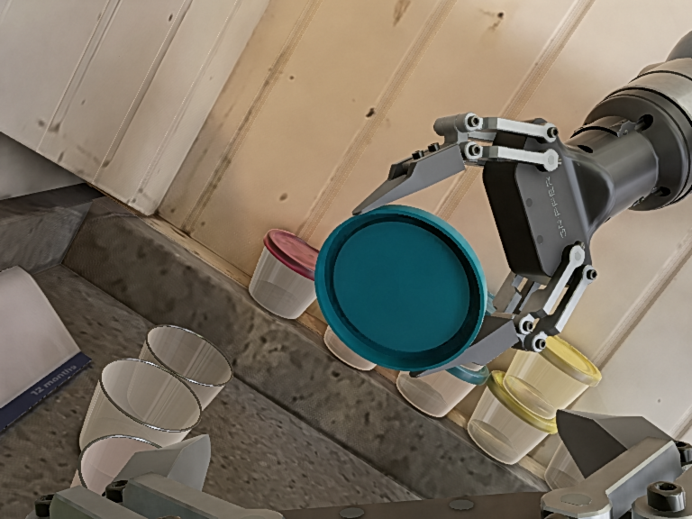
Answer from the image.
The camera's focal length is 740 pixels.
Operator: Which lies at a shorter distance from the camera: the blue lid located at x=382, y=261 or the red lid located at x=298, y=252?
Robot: blue lid
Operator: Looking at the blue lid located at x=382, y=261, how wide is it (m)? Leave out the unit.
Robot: 0.082
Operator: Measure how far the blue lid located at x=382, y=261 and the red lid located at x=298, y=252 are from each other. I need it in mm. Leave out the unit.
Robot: 373
